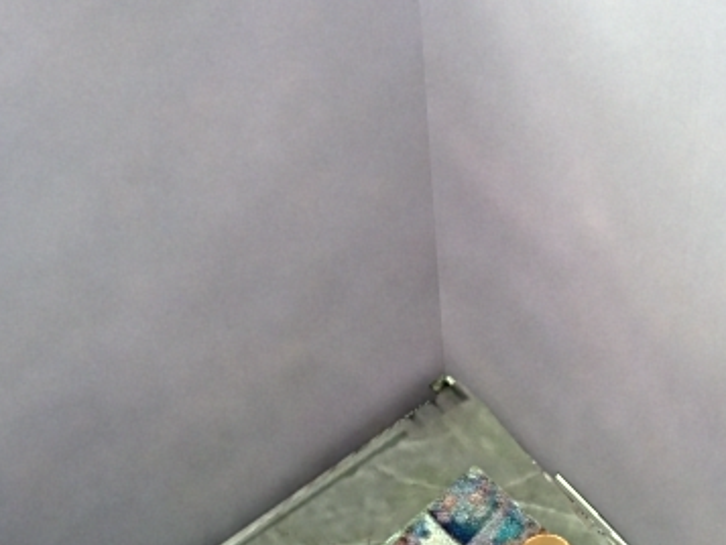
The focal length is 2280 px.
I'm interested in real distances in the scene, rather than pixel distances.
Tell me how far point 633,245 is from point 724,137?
0.916 feet

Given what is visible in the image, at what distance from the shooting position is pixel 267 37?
6.159 feet

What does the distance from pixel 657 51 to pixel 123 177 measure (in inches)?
19.03

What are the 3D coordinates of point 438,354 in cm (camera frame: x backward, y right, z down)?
(-249.0, 8.2, 9.0)

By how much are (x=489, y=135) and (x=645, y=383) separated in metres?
0.269

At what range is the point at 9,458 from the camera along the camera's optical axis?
6.812 ft

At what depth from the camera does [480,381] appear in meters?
2.454

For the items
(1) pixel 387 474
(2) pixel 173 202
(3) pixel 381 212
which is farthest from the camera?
(1) pixel 387 474

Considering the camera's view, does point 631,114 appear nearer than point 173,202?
Yes

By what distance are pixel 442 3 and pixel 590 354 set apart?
0.395 m

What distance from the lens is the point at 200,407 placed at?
2226 millimetres

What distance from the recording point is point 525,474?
2.443 m

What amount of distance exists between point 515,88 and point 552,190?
0.111 m

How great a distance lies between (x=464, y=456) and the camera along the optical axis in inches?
96.82

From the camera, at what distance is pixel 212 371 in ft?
7.194

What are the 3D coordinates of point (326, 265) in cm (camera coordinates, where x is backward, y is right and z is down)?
(-219.3, -3.5, -0.7)

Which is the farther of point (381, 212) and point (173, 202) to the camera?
point (381, 212)

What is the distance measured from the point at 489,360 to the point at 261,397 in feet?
0.847

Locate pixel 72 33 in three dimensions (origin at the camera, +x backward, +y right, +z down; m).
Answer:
(-1.724, -0.218, -0.179)

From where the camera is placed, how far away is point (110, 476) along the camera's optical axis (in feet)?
7.247

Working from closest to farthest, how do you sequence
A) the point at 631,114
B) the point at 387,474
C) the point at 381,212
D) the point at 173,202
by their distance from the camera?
the point at 631,114 < the point at 173,202 < the point at 381,212 < the point at 387,474

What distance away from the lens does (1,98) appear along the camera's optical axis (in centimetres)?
172.7
